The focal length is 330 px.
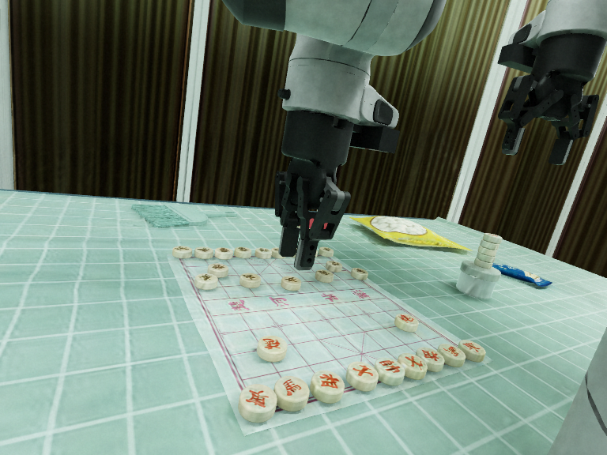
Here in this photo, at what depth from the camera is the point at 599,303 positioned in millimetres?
598

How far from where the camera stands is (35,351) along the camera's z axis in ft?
0.787

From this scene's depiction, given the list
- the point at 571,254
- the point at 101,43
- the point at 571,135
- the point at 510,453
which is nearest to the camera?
the point at 510,453

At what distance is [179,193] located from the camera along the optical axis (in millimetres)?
1054

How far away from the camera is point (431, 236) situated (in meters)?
0.752

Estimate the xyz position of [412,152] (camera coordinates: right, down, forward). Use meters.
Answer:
(0.411, -0.283, 1.255)

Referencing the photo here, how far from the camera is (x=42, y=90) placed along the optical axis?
96.9 cm

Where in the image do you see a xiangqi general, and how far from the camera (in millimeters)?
(386, 369), 275 millimeters

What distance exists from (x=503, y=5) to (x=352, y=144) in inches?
45.66

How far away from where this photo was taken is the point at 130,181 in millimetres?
1062

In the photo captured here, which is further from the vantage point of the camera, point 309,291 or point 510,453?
point 309,291

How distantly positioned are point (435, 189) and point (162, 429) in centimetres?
126.8

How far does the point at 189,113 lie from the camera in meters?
1.003

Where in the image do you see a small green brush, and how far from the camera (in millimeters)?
[177, 215], 625 millimeters

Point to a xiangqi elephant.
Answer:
[437, 360]

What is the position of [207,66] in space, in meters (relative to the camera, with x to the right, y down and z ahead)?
(-0.290, -0.485, 1.008)

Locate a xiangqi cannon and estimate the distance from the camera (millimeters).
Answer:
[265, 347], 273 millimeters

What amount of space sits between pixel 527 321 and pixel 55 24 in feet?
4.269

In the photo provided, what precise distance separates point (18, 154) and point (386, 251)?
1.116 metres

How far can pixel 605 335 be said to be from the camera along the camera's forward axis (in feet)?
0.219

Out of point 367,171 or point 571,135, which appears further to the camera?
point 367,171
